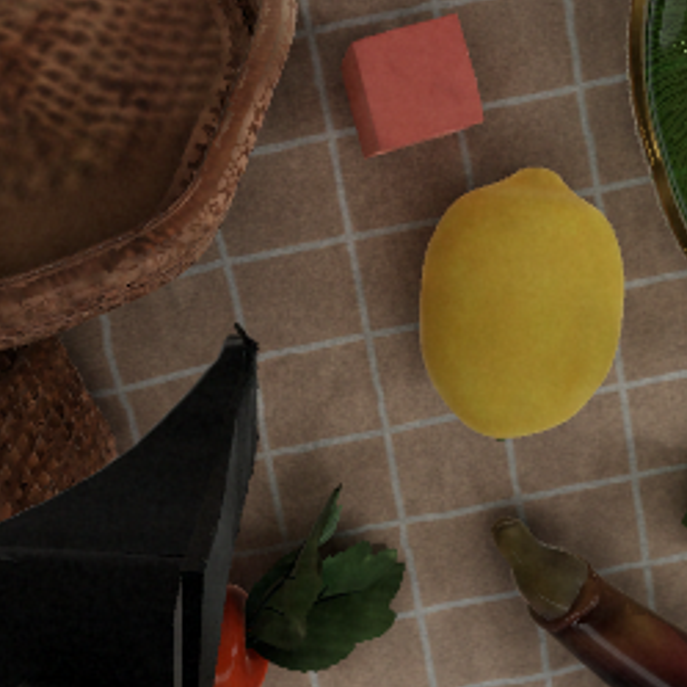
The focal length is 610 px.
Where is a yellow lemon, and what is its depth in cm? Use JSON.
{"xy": [558, 296], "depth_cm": 17.5}
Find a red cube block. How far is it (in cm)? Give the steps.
Location: (401, 64)
Endpoints: (350, 102), (471, 67)
Apparent span = √((471 − 350)² + (102 − 67)²) = 126 px
Physical span ≈ 4.2 cm
Distance from the camera = focal length × physical span / apparent span = 610 × 4.2 / 126 = 20.3 cm
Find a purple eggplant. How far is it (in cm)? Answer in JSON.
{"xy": [663, 682], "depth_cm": 21.9}
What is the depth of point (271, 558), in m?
0.247
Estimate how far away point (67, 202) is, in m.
0.172
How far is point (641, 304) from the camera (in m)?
0.240
